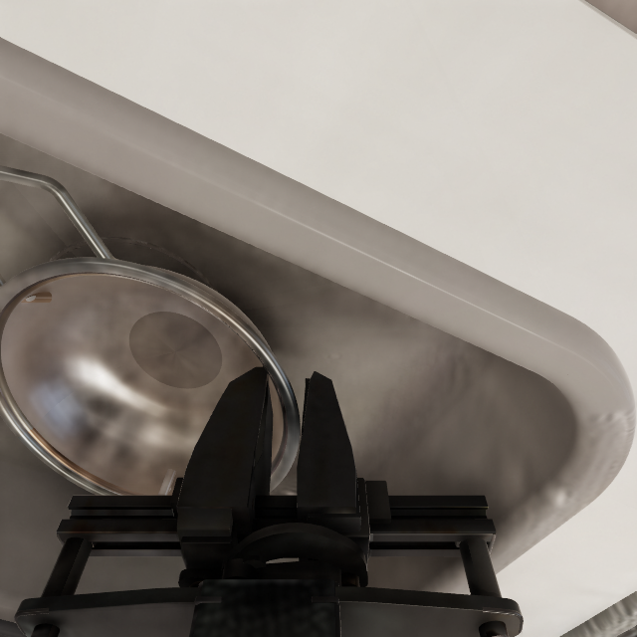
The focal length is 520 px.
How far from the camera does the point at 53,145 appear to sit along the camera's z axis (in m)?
0.082

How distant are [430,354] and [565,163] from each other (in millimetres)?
101

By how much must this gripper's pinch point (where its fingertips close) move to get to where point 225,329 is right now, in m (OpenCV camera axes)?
(-0.021, -0.021, 0.012)

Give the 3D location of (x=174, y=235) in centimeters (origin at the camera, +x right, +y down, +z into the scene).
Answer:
(-4.3, -2.5, 15.8)

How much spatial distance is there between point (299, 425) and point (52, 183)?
88 mm

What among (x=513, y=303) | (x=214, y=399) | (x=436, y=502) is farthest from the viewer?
(x=214, y=399)

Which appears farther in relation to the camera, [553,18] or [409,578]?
[409,578]

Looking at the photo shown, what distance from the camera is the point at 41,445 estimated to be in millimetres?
173

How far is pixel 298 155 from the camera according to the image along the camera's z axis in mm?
88

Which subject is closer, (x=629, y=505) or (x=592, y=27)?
(x=592, y=27)

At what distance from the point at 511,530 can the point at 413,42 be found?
11.9cm

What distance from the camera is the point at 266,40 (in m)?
0.078

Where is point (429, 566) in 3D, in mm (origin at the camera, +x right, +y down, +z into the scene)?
(34, 76, 160)

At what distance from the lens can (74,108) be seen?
0.257ft

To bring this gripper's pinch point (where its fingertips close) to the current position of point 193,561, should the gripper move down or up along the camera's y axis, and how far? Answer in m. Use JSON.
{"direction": "down", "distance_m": 0.028}

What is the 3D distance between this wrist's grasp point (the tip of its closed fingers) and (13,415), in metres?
0.088

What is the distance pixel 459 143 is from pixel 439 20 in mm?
19

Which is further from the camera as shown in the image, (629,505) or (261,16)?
(629,505)

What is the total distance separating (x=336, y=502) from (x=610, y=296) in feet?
0.226

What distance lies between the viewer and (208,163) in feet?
0.274

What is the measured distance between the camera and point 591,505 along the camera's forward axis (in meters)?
0.139

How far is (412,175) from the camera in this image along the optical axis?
3.51 inches

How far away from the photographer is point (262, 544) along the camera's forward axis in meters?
0.105

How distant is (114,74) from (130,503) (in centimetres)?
9.2

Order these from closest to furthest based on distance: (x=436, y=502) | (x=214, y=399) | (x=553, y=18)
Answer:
(x=553, y=18) < (x=436, y=502) < (x=214, y=399)

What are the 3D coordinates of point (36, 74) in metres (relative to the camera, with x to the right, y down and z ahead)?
(-0.042, -0.036, 0.078)

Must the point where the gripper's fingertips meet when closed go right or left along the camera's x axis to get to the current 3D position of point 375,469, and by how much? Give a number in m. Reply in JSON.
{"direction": "right", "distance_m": 0.032}
